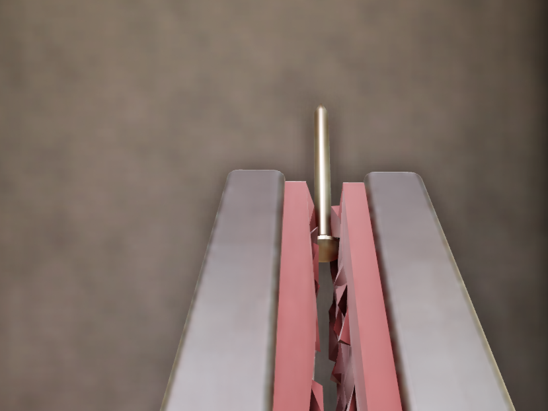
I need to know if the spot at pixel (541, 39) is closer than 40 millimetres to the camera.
Nope.
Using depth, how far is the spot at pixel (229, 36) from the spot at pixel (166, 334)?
~38 millimetres.
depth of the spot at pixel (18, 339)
~94 millimetres.
